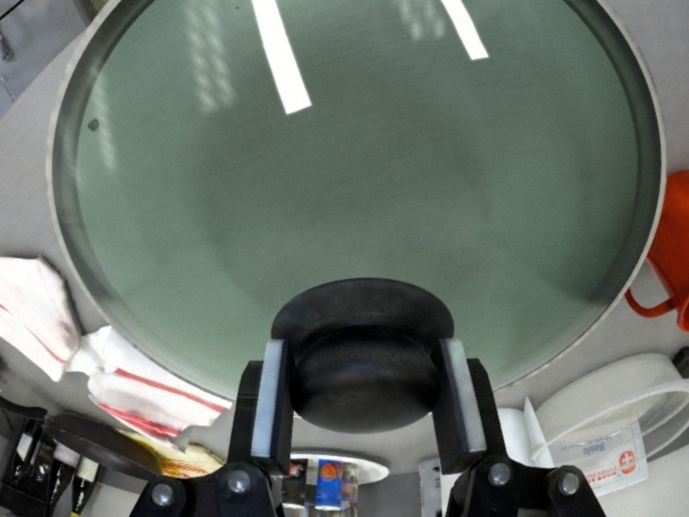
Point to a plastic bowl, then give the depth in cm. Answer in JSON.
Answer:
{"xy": [658, 359], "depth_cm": 30.8}

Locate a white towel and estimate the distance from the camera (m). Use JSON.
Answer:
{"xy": [46, 338], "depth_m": 0.293}

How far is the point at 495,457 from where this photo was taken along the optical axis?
0.234 feet

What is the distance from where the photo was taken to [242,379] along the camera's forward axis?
94mm

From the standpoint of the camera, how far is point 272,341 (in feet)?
0.328

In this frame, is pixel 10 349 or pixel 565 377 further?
pixel 10 349

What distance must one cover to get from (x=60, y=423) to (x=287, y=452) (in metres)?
0.745

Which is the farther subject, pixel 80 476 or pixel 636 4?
pixel 80 476

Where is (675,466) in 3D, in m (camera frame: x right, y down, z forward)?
(0.639, 0.405, 0.401)

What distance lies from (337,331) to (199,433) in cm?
55.0

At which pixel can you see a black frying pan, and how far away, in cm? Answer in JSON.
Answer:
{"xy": [115, 458], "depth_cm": 70.8}

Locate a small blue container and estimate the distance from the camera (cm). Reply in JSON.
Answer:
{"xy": [329, 482], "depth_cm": 48.9}

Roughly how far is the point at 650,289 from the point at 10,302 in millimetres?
633

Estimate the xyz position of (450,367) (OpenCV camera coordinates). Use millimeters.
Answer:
(29, 30, 92)

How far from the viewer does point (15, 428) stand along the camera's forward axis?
2.377 feet

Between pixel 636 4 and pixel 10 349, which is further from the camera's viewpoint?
pixel 10 349

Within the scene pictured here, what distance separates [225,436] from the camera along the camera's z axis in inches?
20.03

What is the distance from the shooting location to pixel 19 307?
265mm

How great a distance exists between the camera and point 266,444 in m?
0.077

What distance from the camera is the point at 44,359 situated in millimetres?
370

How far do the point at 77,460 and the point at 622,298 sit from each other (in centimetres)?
128.0
